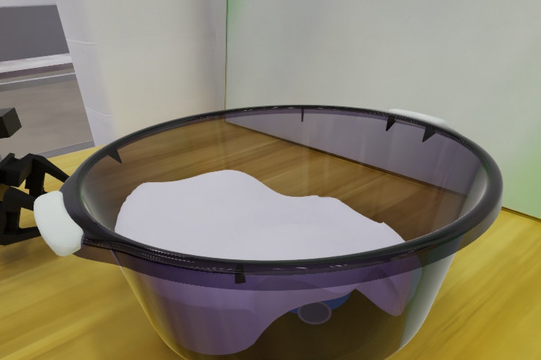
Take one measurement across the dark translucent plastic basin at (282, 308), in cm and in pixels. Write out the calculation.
True size: about 25.7 cm
Opposite edges: (48, 245), (467, 245)
Size in the image = 467 - 48 = 419 px
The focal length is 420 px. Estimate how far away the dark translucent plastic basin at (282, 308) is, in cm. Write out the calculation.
Distance = focal length * true size / size in the image = 420 * 25.7 / 419 = 25.8 cm
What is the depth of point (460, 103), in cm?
61.1
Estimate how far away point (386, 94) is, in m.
0.696
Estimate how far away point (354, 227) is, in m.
0.484
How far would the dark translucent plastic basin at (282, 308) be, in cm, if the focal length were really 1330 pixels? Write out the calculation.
Distance = focal length * true size / size in the image = 1330 * 25.7 / 419 = 81.6 cm
